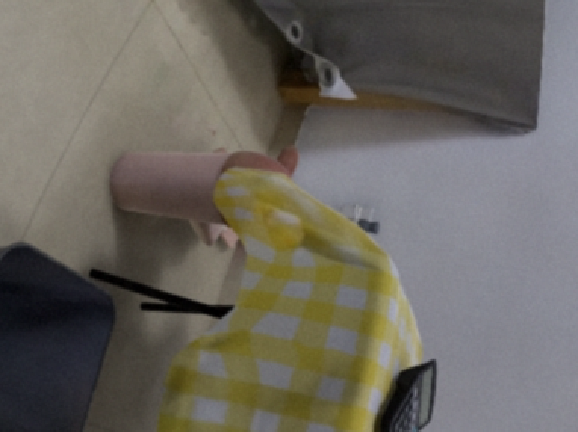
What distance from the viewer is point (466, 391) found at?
1.188 meters

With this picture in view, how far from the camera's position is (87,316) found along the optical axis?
0.736 meters

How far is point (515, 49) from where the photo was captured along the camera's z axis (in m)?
1.256

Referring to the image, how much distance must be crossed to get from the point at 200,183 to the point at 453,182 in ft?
2.550

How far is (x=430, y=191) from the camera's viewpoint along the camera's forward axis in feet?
4.839

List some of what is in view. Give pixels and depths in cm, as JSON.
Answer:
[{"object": "dark grey bin", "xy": [26, 385], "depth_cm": 71.3}, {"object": "black calculator", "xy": [406, 423], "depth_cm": 67.0}]

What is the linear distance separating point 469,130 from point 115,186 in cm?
98.8

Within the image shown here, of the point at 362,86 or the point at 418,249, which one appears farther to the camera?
the point at 362,86

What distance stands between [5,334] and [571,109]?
1499 mm

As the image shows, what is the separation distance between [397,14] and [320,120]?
1.631ft

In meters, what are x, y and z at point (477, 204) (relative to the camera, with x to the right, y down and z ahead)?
(0.486, -0.032, 1.413)

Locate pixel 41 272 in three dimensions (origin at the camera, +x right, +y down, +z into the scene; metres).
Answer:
(-0.313, 0.068, 0.668)

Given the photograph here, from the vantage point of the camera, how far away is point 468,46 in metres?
1.291

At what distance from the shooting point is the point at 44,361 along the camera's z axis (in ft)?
2.370

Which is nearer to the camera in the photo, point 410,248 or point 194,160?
point 194,160

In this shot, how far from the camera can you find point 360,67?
143.7 centimetres

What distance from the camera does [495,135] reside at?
1.502 meters
